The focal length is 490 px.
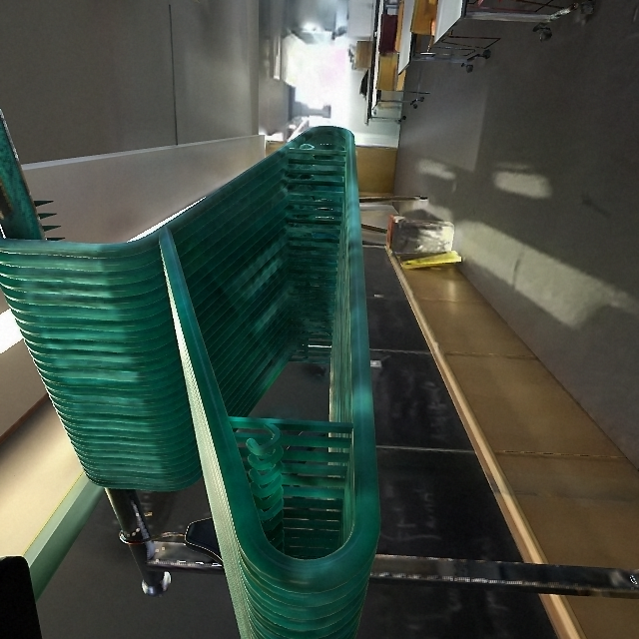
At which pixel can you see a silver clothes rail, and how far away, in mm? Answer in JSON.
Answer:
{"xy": [585, 583], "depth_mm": 566}

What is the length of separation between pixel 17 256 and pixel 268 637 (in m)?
0.24

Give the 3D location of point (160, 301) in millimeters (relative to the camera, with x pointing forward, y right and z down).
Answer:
(320, -103, -12)

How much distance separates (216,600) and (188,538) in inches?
44.39

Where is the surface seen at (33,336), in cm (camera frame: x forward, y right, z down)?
(33.0, -19.1, 1.2)

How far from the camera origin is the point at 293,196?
45.4 centimetres

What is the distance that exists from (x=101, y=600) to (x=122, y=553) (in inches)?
6.69

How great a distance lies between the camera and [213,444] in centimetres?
18.1

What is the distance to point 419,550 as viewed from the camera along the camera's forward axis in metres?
1.68

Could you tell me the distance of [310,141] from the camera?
1.494ft

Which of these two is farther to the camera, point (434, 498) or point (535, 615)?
point (434, 498)

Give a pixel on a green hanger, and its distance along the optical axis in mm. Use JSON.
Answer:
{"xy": [246, 534], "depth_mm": 152}

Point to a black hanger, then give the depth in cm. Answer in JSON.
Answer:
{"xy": [200, 541], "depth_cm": 52.1}

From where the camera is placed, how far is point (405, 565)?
1.880 feet

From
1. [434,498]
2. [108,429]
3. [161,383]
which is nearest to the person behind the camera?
[161,383]

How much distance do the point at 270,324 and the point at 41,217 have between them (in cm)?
22.7

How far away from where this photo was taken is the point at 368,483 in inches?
6.60

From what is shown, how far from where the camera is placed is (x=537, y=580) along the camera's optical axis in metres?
0.57

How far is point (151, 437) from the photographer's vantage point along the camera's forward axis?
38.7cm

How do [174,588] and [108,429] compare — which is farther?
[174,588]
